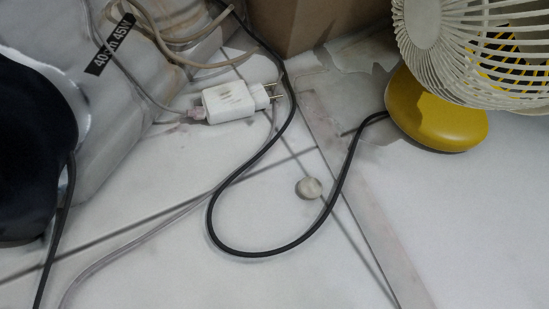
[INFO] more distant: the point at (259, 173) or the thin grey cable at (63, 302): the point at (259, 173)
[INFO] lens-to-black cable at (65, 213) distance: 32.3 cm
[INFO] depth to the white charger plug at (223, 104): 40.9 cm
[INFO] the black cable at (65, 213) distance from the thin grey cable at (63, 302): 7.0 cm
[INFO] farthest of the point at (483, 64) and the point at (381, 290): the point at (483, 64)
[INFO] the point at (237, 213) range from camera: 37.0 cm
